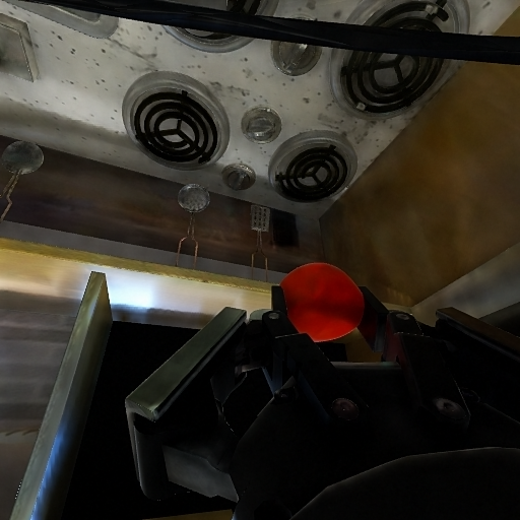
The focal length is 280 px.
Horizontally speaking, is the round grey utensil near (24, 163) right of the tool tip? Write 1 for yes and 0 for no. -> 0
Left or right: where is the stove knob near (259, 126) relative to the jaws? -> left
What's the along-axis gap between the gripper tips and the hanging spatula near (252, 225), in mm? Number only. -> 239
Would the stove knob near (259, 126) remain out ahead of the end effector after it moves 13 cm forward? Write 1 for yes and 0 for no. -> 1
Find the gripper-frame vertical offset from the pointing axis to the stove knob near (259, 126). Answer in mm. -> 129 up
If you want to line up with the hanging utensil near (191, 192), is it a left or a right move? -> left
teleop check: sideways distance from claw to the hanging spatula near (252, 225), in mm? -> 49 to the left
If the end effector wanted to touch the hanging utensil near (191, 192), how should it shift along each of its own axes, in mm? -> 132 to the left; 47 up; 236 forward
